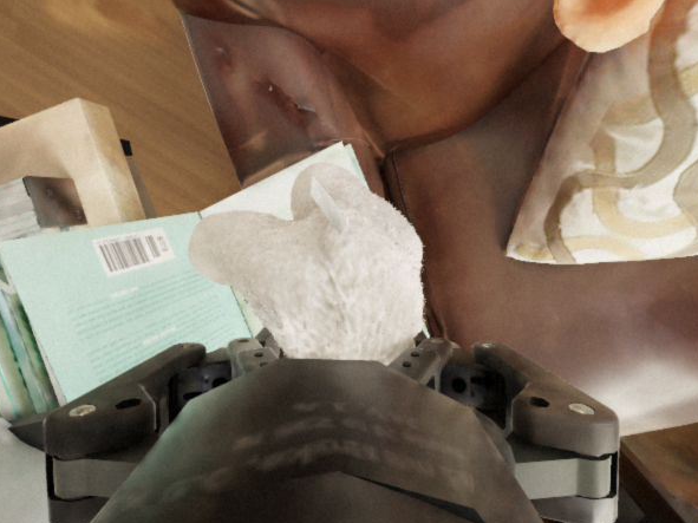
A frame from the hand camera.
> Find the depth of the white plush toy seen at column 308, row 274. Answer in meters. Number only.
0.145
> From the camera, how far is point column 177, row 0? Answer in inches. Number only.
12.7
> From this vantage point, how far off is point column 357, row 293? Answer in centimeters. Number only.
14.2
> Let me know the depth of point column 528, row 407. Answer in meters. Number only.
0.094
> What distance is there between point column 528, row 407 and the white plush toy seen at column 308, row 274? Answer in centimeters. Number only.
8.5
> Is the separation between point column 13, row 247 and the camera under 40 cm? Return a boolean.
true
